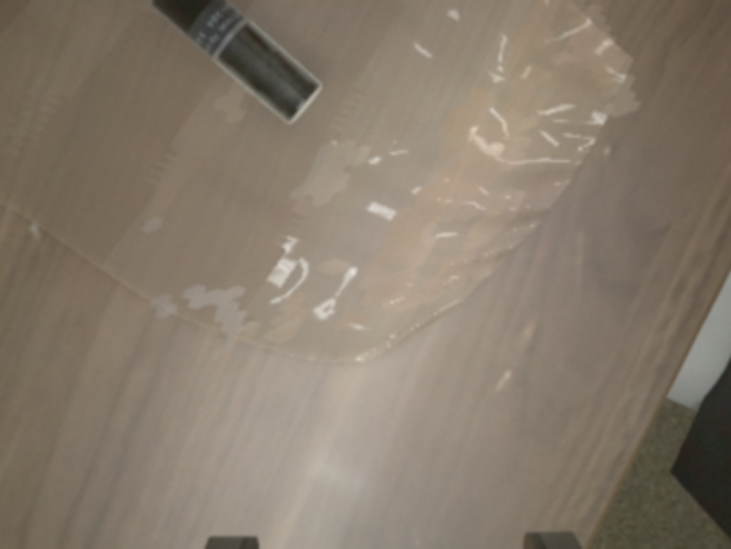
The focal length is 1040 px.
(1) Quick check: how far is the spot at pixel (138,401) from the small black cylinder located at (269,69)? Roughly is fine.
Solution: around 13 cm
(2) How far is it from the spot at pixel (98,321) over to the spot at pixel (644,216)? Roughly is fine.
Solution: around 20 cm
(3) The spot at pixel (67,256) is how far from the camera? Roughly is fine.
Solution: around 38 cm
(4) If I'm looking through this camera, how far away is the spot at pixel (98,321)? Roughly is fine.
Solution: around 38 cm
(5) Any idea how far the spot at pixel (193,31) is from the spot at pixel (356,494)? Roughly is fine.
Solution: around 18 cm
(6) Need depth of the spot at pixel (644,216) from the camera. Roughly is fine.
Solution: around 38 cm
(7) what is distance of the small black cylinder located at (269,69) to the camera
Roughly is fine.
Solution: around 35 cm
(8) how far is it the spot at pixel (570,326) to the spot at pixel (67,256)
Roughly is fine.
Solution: around 19 cm
